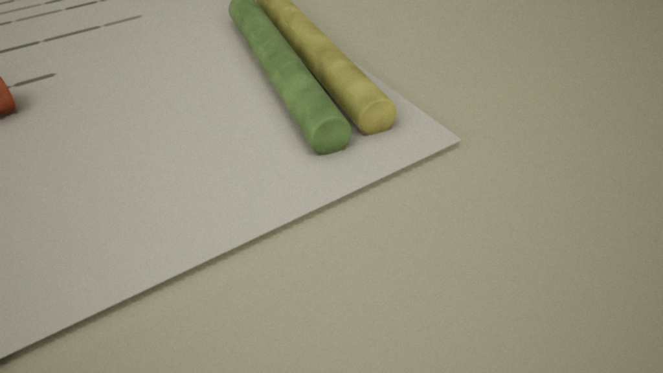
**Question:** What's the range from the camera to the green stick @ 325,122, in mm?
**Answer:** I'd estimate 109 mm.

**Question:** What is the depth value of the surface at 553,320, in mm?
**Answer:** The camera is 82 mm from the surface at 553,320.

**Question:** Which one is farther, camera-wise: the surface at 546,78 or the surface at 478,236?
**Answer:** The surface at 546,78 is more distant.

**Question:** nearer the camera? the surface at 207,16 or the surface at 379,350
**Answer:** The surface at 379,350 is closest.

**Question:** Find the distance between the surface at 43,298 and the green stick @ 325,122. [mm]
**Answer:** Roughly 60 mm in a straight line.

